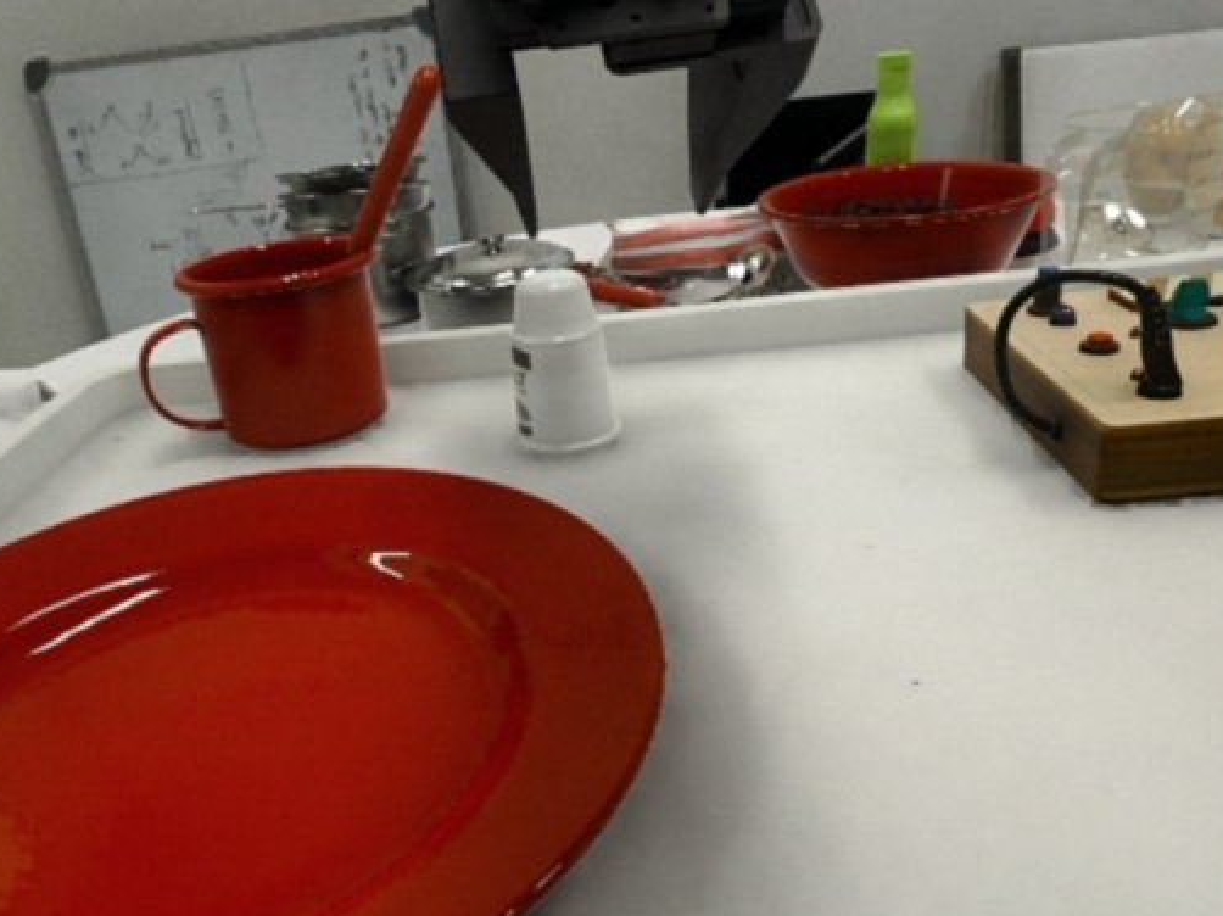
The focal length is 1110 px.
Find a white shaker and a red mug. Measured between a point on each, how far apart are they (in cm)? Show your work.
White shaker: pixel (573, 417), depth ≈ 45.4 cm
Red mug: pixel (286, 388), depth ≈ 48.5 cm
Gap in the image plane ≈ 12.6 cm
Depth gap = 48.5 − 45.4 = 3.1 cm
Straight-line distance = √(gap in the image plane² + depth gap²) = √(12.6² + 3.1²) = 13.0 cm
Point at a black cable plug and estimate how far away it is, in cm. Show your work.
Position in the image: (1163, 344)
Edge pixels: (1144, 292), (1165, 387)
Apparent span = √((1165 − 1144)² + (387 − 292)²) = 97 px
Actual span ≈ 3.3 cm
Distance from the camera = focal length × actual span / apparent span = 1110 × 3.3 / 97 = 37.8 cm
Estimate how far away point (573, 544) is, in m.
0.342
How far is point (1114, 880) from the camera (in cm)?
22.9
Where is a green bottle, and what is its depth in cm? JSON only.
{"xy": [885, 135], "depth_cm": 71.2}
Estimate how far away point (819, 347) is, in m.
0.550
